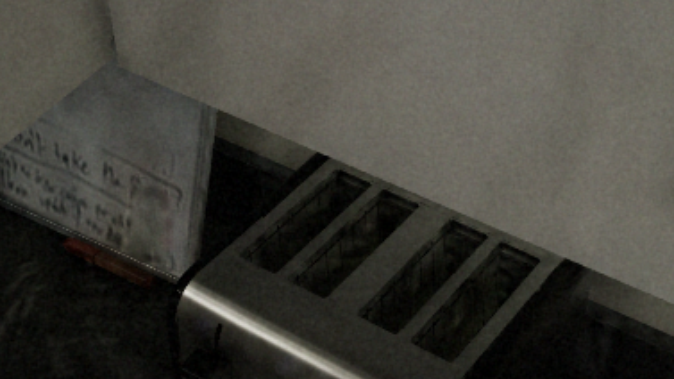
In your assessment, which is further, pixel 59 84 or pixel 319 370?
pixel 319 370

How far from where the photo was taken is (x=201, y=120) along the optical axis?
115.3 centimetres

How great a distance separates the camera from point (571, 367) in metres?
1.107

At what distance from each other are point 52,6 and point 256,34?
4.55 inches

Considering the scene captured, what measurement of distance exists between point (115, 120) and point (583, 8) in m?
0.763

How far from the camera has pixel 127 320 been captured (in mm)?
1204

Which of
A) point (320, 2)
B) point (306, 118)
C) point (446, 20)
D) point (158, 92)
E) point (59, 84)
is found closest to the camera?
point (446, 20)

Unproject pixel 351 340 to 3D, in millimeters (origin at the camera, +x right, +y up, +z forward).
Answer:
(10, -111, 927)

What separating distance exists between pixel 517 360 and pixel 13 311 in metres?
0.529

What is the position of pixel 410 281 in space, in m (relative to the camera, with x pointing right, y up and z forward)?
(0.058, -0.073, 1.009)

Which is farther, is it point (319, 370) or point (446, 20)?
point (319, 370)

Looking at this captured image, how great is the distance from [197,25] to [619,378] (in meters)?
0.575

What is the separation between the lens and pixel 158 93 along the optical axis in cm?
117.1

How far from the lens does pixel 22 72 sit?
2.186 feet

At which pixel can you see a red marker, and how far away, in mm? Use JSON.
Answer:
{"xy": [111, 261], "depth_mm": 1245}

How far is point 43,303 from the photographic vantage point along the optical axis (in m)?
1.225

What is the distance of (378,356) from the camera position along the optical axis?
91.4 cm

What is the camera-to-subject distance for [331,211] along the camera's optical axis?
3.619 ft
